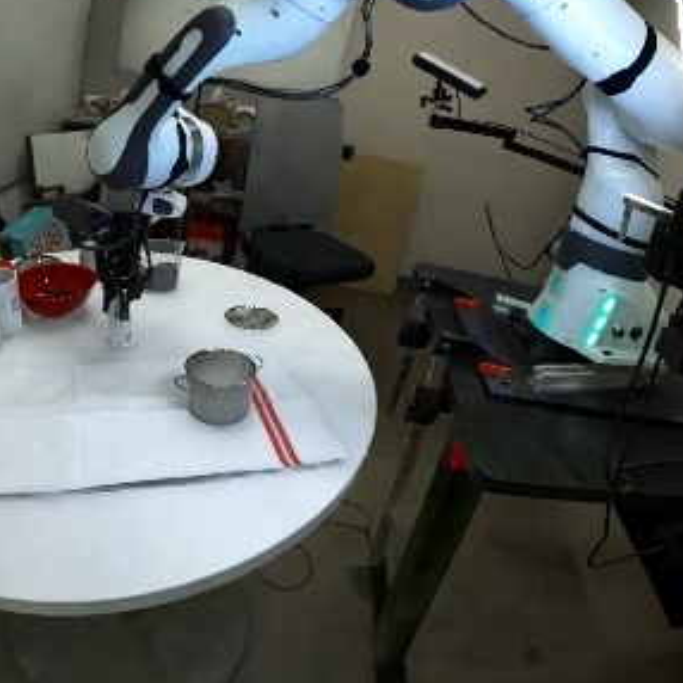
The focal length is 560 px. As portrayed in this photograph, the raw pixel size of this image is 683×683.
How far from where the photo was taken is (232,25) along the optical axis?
0.52 m

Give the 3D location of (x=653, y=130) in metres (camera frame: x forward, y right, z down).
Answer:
(0.528, 0.347, -0.244)

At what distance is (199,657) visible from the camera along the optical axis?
1083 millimetres

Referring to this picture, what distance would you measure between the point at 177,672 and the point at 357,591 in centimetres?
52.4

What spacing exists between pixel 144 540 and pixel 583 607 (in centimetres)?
137.2

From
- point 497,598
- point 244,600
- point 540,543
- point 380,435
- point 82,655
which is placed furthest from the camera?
point 380,435

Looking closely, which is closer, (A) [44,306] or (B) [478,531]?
(A) [44,306]

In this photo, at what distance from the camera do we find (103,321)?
910 millimetres

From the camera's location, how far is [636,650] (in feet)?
4.09

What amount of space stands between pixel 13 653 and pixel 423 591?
94.6cm

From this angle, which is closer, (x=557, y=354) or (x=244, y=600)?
(x=557, y=354)

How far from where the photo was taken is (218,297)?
1066 millimetres

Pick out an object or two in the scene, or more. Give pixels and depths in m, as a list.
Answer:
- white towel [51, 404]: 0.680 m
- steel pot [223, 373]: 0.781 m
- red bowl [46, 273]: 0.941 m

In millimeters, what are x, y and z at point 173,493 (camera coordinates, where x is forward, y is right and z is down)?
(603, -195, 172)

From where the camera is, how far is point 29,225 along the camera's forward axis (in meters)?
1.73

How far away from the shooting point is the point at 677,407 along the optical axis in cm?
67.8

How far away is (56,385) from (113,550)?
1.032 ft

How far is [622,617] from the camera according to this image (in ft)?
4.46
